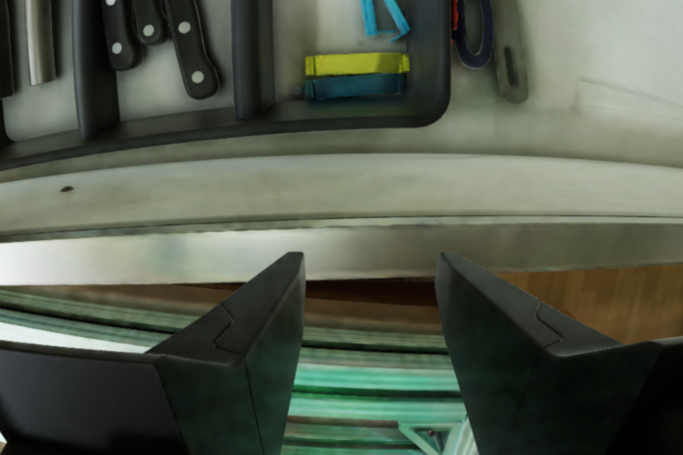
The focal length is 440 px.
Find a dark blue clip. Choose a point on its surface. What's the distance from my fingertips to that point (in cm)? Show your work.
Where the fingertips would meet: at (371, 271), depth: about 11.1 cm
Dark blue clip: at (372, 87), depth: about 25.6 cm
Forward = object depth - fingertip depth = 25.6 - 11.1 = 14.5 cm
Right of the fingertips: about 0.7 cm
Down from the fingertips: about -10.9 cm
Straight-line distance = sqrt(forward^2 + right^2 + down^2) = sqrt(14.5^2 + 0.7^2 + (-10.9)^2) = 18.2 cm
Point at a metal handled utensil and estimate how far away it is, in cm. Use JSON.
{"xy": [46, 73], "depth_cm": 22.7}
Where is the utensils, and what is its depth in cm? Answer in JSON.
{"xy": [201, 87], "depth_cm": 24.3}
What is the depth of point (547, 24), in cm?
26.1
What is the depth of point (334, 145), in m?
0.29
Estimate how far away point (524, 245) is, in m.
0.15
